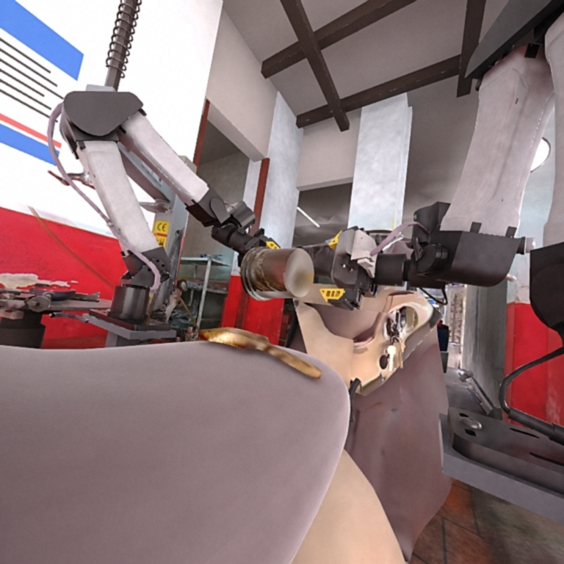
how much deeper in the frame is the spot at pixel (372, 455) than the brush @ (253, 339)
Round it.
=> 0.28 m more distance.
Can you tell how far the bucket @ (285, 277) is from the camera? Round it.
=> The bucket @ (285, 277) sits about 0.44 m away.
Can you tell if the spot at pixel (43, 469) is closer to the camera than the spot at pixel (266, 425)? (yes/no)
=> Yes
Which one is deeper in the image, the spot at pixel (416, 514) or the spot at pixel (533, 113)?
=> The spot at pixel (416, 514) is further away.
Which sits further from the lens, the spot at pixel (557, 19) or the spot at pixel (448, 522)?
=> The spot at pixel (448, 522), by depth.
